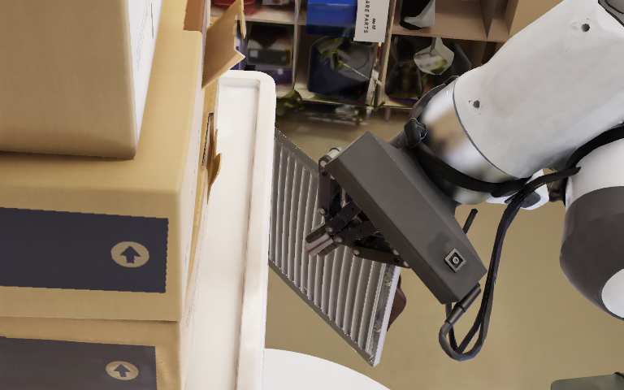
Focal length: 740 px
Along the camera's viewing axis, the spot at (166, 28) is 43.0 cm out.
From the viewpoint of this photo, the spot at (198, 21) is 43.9 cm away.
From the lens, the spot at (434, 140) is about 52.8 cm away.
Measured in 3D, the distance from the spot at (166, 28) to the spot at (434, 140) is 20.6 cm.
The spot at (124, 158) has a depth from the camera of 35.2 cm.
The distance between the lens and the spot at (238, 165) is 66.7 cm.
